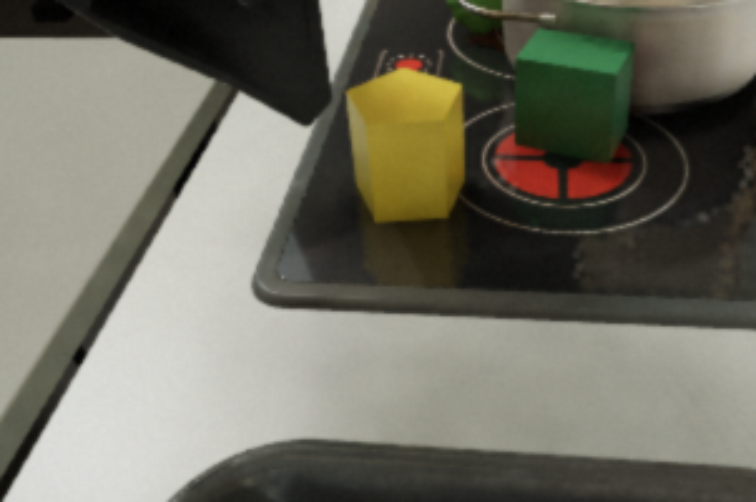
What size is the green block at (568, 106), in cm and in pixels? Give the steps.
Real span ≈ 4.4 cm
Endpoints: (562, 152), (580, 35)
Apparent span = √((580 − 562)² + (152 − 35)²) = 118 px
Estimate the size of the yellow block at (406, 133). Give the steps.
Real span ≈ 5.4 cm
Endpoints: (402, 68), (412, 220)
Apparent span = √((412 − 402)² + (220 − 68)²) = 152 px
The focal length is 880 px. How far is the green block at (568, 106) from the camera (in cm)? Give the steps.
Distance = focal length × real span / apparent span = 880 × 4.4 / 118 = 32.8 cm
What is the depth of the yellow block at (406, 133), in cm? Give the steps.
Distance = focal length × real span / apparent span = 880 × 5.4 / 152 = 31.3 cm
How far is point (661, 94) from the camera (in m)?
0.341
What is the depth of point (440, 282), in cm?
27.8
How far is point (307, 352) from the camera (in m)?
0.260
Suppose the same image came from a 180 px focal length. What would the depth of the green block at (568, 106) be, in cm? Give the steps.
Distance = focal length × real span / apparent span = 180 × 4.4 / 118 = 6.7 cm
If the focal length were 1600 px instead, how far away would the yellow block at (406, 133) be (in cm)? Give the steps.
Distance = focal length × real span / apparent span = 1600 × 5.4 / 152 = 56.8 cm
